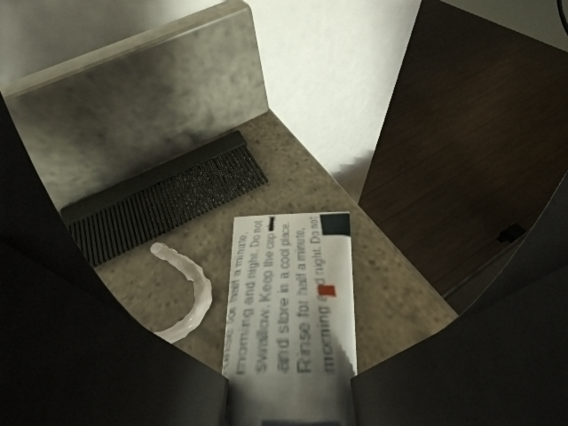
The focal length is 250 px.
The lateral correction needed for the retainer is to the left.
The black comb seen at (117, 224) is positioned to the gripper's left.
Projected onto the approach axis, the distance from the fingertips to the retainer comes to 0.07 metres.
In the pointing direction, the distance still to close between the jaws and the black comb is 0.09 metres.
